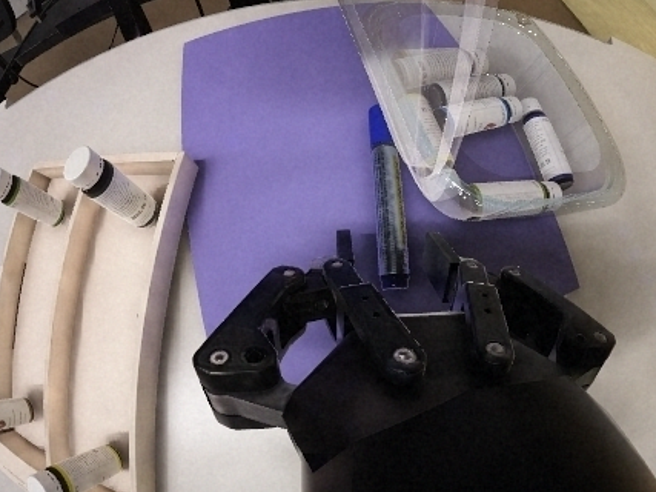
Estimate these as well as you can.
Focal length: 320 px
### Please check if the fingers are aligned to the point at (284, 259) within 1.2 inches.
No.

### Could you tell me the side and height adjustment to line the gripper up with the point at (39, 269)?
11.2 inches to the left, 0.7 inches down.

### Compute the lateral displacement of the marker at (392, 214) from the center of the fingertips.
0.2 inches to the right.

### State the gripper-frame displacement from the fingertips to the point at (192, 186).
5.0 inches to the left, 1.0 inches up, 2.0 inches forward.

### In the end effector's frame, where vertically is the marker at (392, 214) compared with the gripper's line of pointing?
0.5 inches up.

